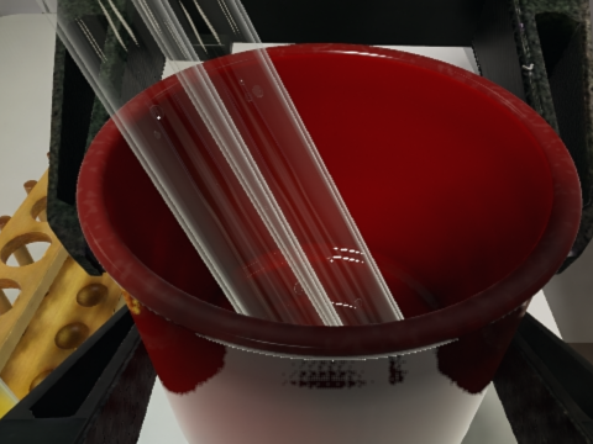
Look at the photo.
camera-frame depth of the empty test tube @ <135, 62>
About 7.7 centimetres from the camera.
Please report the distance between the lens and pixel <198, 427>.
Somewhere near 9.1 centimetres.
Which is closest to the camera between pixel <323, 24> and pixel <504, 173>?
Going with pixel <504, 173>.
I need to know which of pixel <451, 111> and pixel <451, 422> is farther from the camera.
Pixel <451, 111> is farther.
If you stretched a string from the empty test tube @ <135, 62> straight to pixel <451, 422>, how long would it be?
About 7.8 centimetres apart.
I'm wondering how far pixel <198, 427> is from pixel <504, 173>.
Best guess: 7.6 centimetres.
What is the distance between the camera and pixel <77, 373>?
Around 9.9 centimetres.
